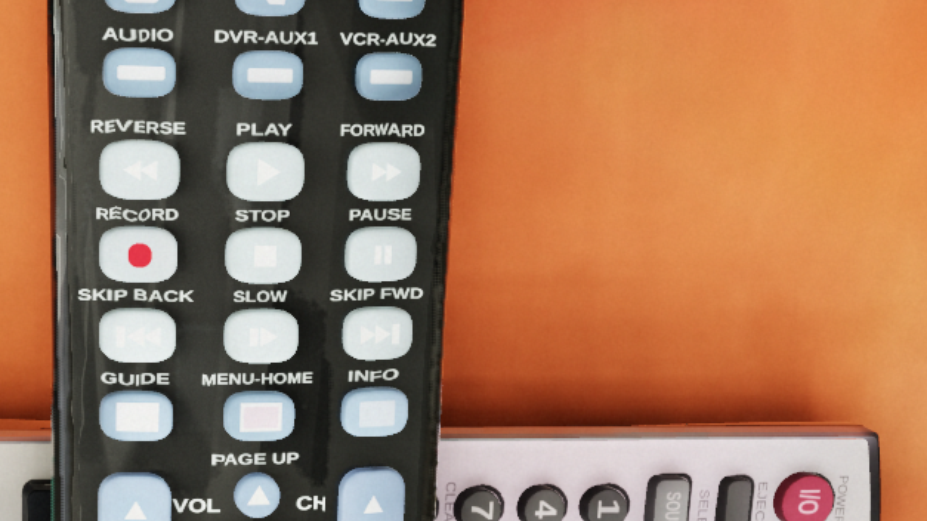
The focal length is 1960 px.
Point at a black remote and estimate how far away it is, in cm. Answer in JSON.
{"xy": [232, 299], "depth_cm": 22.5}
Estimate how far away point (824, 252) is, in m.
0.281
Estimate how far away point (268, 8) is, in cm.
21.6
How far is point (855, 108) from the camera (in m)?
0.272
